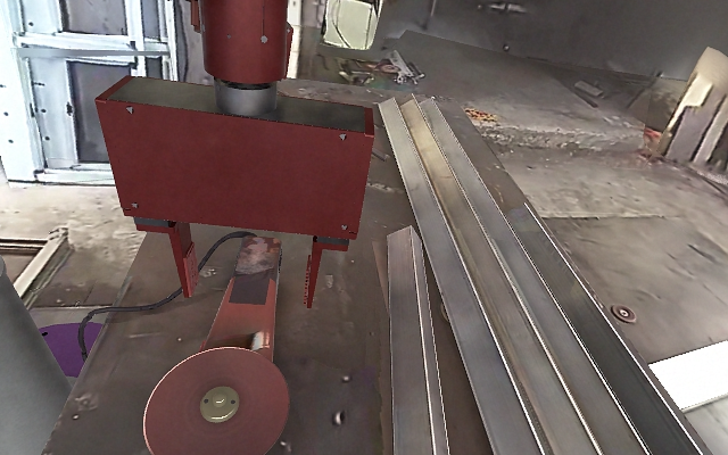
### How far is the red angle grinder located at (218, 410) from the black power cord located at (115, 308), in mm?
222

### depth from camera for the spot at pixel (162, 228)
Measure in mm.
298

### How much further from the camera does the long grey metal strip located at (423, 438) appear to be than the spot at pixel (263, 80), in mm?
151

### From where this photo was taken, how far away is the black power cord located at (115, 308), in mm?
463

